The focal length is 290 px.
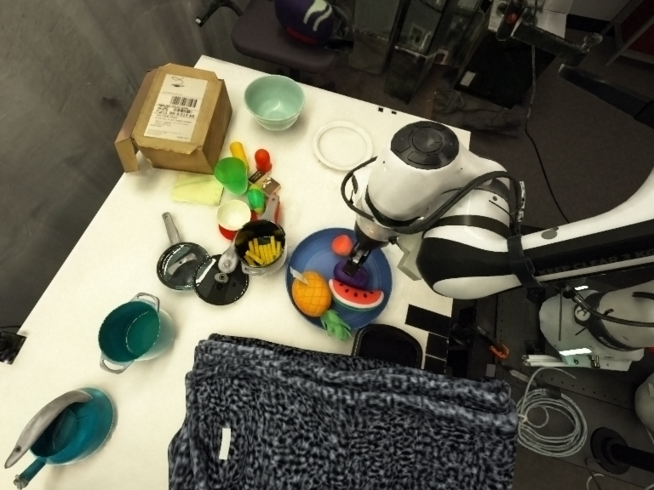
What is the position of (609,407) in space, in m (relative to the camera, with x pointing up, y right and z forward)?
(-0.389, 0.673, 0.687)

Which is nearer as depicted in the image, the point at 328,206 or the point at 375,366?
the point at 375,366

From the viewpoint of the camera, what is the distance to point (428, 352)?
66.2 cm

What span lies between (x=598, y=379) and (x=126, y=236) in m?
1.196

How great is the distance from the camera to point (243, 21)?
1.321 metres

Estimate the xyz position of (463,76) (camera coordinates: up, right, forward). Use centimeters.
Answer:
(103.7, 84.3, 177.6)

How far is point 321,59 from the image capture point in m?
1.271

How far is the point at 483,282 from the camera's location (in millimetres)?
299

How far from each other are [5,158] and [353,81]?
1.903 metres

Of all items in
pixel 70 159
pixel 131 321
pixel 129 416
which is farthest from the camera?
pixel 70 159

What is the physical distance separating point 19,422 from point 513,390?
1.044 m

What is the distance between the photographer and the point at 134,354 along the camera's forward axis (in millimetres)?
608

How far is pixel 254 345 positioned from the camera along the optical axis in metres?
0.612

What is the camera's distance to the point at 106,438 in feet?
1.821

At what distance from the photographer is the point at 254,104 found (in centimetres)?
83.0

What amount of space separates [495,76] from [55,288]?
87.76 inches

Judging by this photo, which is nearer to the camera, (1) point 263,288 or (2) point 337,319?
(2) point 337,319
